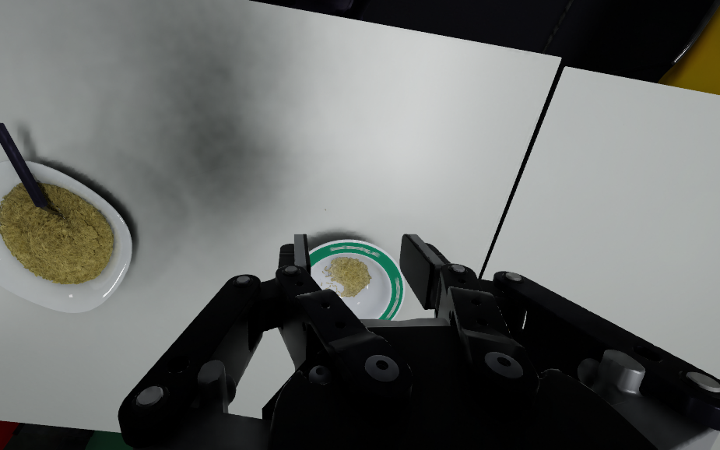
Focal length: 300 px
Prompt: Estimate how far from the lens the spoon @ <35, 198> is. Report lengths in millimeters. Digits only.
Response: 316

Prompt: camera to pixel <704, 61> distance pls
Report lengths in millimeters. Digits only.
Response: 757

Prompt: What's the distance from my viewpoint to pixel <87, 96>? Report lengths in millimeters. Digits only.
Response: 315

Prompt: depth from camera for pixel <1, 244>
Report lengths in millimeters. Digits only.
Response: 343

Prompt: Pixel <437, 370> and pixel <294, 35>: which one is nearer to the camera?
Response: pixel <437, 370>

